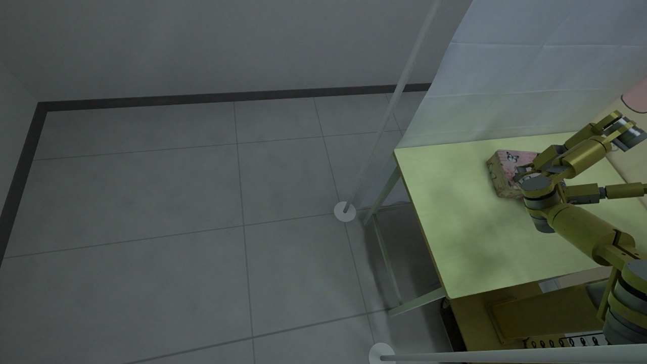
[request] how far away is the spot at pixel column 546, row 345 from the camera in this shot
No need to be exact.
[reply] 1.4 m
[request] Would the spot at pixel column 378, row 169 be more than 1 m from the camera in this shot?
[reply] Yes
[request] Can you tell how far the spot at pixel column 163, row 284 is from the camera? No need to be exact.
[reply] 1.6 m
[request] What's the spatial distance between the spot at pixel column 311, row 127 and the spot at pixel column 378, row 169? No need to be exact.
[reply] 0.6 m
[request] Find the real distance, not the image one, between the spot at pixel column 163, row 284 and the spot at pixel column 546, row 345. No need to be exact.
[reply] 1.9 m
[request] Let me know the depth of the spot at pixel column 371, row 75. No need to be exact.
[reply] 2.3 m
